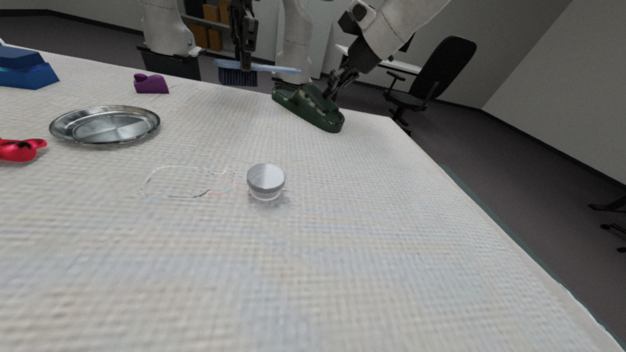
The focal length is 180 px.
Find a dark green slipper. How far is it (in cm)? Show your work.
Location: (305, 102)
Opposite edges: (301, 117), (319, 88)
Span in pixels = √((319 − 301)² + (117 − 88)²) = 34 px
Real span ≈ 10.0 cm
Depth = focal length × real span ÷ span in pixels = 180 × 10.0 ÷ 34 = 52.9 cm
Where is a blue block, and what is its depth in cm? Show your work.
Location: (35, 73)
Opposite edges: (26, 89), (31, 50)
Span in pixels = √((31 − 26)² + (89 − 50)²) = 39 px
Real span ≈ 8.2 cm
Depth = focal length × real span ÷ span in pixels = 180 × 8.2 ÷ 39 = 37.8 cm
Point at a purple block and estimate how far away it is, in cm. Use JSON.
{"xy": [150, 82], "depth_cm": 45.3}
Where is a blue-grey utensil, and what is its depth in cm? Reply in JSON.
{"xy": [238, 78], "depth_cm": 43.0}
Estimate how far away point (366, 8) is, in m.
0.358
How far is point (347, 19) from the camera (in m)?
0.375
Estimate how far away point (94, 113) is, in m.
0.353
